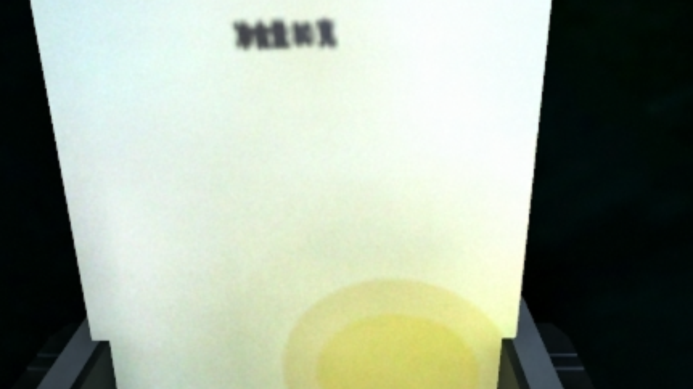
Q: Camera-to-surface at <266, 253> range?
[A] 0.117 m
[B] 0.065 m
[C] 0.036 m
A: [A]
Q: Estimate the camera's range to the surface at <661, 55>.
[A] 0.160 m
[B] 0.108 m
[C] 0.049 m
[D] 0.073 m
A: [A]
Q: How far back from the lens is the surface at <153, 192>?
[A] 0.066 m
[B] 0.113 m
[C] 0.330 m
[D] 0.193 m
A: [B]
Q: For this image, determine the depth of the surface at <53, 251>.
[A] 0.248 m
[B] 0.176 m
[C] 0.125 m
A: [B]
Q: Estimate depth: the surface at <438, 278>.
[A] 0.079 m
[B] 0.180 m
[C] 0.119 m
A: [C]
Q: What is the distance between the camera and the surface at <221, 114>?
[A] 0.053 m
[B] 0.109 m
A: [B]
Q: Estimate the camera's range to the surface at <12, 8>.
[A] 1.238 m
[B] 0.311 m
[C] 0.620 m
[D] 0.156 m
A: [D]
